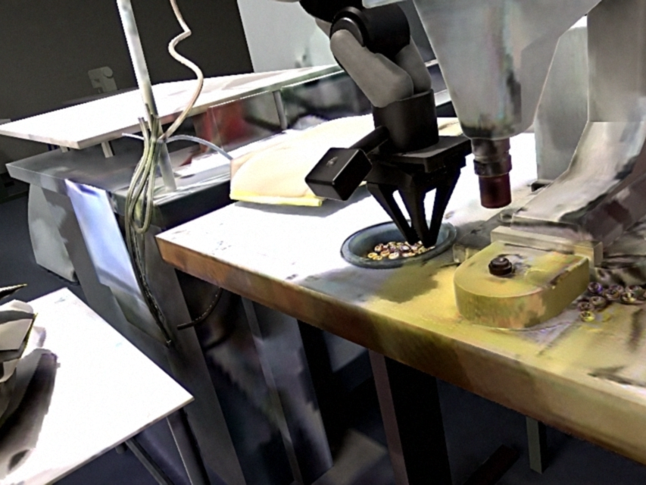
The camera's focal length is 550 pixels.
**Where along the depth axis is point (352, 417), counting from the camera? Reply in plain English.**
Point (352, 417) sits about 57.1 inches away.

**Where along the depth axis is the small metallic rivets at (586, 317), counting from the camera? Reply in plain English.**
The small metallic rivets at (586, 317) sits about 14.6 inches away.

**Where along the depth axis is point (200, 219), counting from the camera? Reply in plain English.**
Point (200, 219) sits about 31.1 inches away.

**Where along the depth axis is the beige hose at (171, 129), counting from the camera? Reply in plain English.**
The beige hose at (171, 129) sits about 36.1 inches away.

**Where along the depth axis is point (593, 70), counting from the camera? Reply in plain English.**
Point (593, 70) sits about 18.9 inches away.

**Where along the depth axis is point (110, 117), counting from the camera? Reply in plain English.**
Point (110, 117) sits about 50.7 inches away.

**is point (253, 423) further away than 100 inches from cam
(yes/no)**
no

